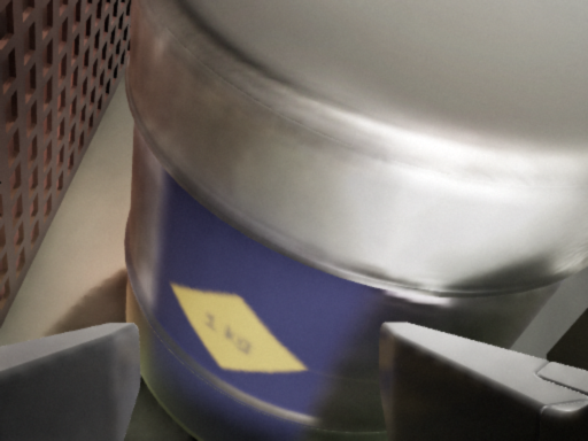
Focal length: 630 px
[request] In your own frame, how far and which ways do you need to move to touch point (369,161)?
1: 2 cm to the right, 3 cm up and 6 cm forward
2: 2 cm to the right, 3 cm down and 6 cm forward
3: 2 cm to the left, 3 cm up and 6 cm forward
4: 2 cm to the left, 3 cm down and 6 cm forward
[reply] 1
[request] does the gripper need to shift left to line up with point (573,37)
1: Yes
2: No
[reply] 2
[request] Should the TCP slide left or right to align with point (63,8)?
1: left
2: right
[reply] 1
[request] In this picture, how far from the camera is point (63,8)?
1: 62 cm
2: 14 cm
3: 132 cm
4: 29 cm
[reply] 4
[request] Would moving the gripper 30 cm in its pointing direction leave it still before point (573,37)?
1: Yes
2: No
[reply] 2
